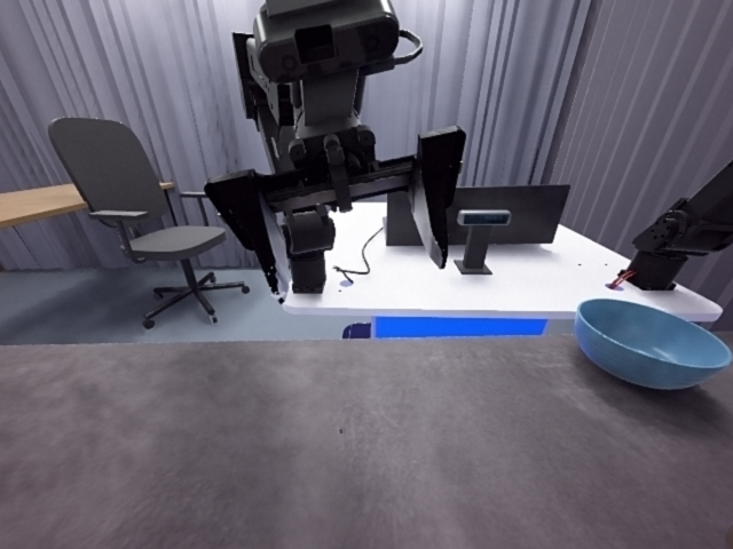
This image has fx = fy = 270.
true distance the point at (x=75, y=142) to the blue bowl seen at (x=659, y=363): 212.9 cm
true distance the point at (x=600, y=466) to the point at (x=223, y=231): 192.0 cm
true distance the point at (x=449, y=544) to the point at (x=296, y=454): 12.5 cm
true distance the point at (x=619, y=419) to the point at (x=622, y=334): 13.7 cm
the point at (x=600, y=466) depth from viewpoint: 21.9 cm
